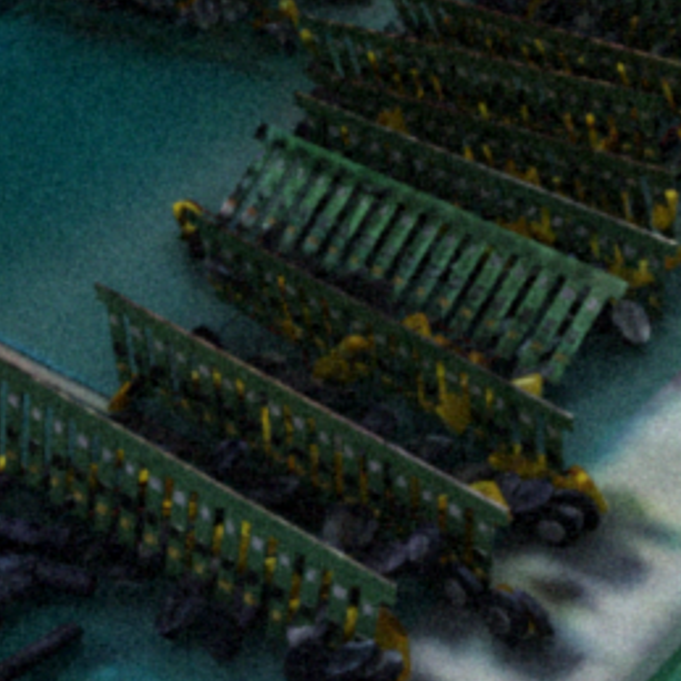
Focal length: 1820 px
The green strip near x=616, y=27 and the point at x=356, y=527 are 24.9 cm apart.
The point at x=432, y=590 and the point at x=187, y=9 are 28.7 cm apart.
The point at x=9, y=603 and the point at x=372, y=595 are 8.6 cm apart.
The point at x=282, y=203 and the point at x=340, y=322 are 6.4 cm apart.
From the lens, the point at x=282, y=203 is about 50.2 cm away.
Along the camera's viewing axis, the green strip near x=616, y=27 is 58.8 cm out.
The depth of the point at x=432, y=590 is 40.8 cm.
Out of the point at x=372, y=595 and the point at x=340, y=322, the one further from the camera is the point at x=340, y=322.
